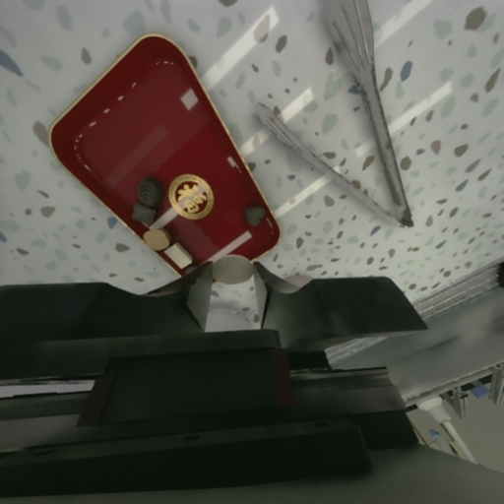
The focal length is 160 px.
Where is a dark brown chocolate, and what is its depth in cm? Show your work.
Location: (149, 197)
Opposite edges: (151, 177), (151, 206)
Span in the image = 206 - 177 = 29 px
Actual span ≈ 3.4 cm
Depth = focal length * actual span / span in the image = 160 * 3.4 / 29 = 18.8 cm
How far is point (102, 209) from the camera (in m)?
0.205
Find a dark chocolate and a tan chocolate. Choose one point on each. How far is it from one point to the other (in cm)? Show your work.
Dark chocolate: at (252, 218), depth ≈ 21.4 cm
Tan chocolate: at (159, 234), depth ≈ 20.3 cm
Offset in the image plane ≈ 12.3 cm
Depth offset = 21.4 - 20.3 = 1.1 cm
Straight-line distance = sqrt(offset in the image plane^2 + depth offset^2) = sqrt(12.3^2 + 1.1^2) = 12.3 cm
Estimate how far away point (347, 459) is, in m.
0.020
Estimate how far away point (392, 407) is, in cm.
2.8
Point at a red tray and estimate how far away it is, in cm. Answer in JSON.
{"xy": [102, 141], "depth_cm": 17.1}
